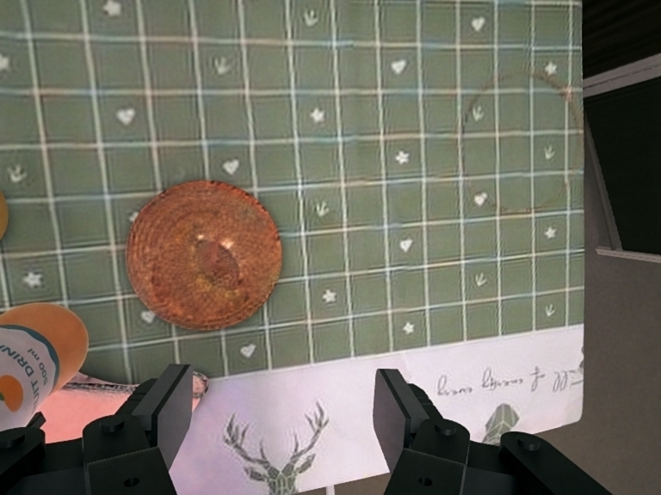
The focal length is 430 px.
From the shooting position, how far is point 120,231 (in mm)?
425

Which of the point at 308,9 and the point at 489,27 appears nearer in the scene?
the point at 308,9

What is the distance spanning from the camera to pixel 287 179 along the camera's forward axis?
0.459 m

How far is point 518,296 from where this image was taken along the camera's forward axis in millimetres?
544

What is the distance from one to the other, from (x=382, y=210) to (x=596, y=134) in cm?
112.7

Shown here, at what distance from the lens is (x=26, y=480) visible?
0.088 meters

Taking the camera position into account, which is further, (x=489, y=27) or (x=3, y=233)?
(x=489, y=27)

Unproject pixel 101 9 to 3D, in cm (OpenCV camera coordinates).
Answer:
(-21.4, -22.3, 40.2)

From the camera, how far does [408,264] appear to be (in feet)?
1.650

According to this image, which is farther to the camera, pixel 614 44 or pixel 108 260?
pixel 614 44

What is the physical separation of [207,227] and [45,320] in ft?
0.579

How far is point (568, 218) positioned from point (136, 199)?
0.510 meters

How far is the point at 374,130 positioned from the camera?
0.477 metres

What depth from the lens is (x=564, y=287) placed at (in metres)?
0.559

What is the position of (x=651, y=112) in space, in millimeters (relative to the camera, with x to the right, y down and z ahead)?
(827, -350, 1113)

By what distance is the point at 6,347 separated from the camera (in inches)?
9.34

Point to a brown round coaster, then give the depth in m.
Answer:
(194, 264), 0.440 m

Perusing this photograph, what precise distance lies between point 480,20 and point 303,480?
0.569 meters
